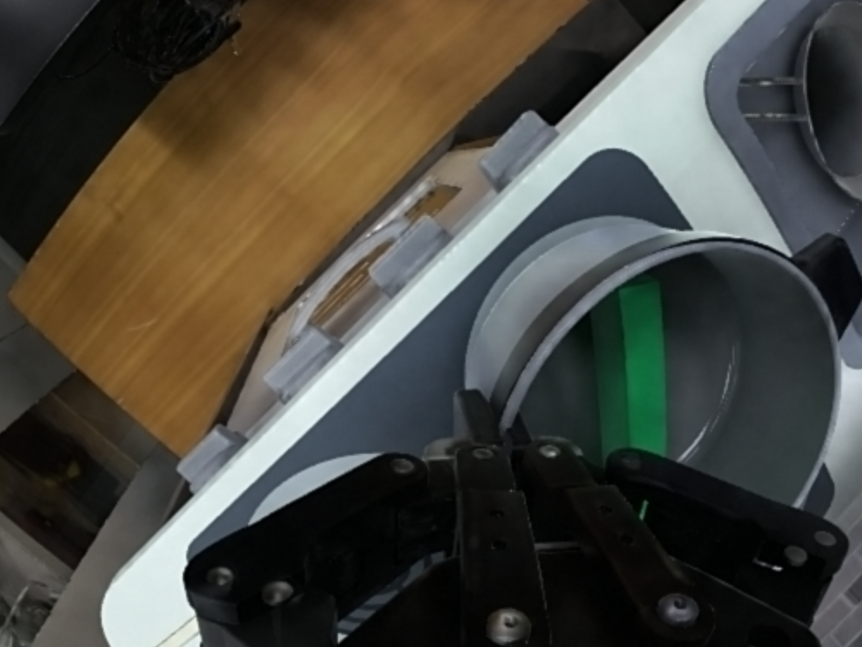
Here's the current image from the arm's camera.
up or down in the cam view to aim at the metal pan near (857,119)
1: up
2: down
1
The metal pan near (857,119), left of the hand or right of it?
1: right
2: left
1
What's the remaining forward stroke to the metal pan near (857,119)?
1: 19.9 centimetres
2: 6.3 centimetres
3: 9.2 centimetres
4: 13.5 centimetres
4
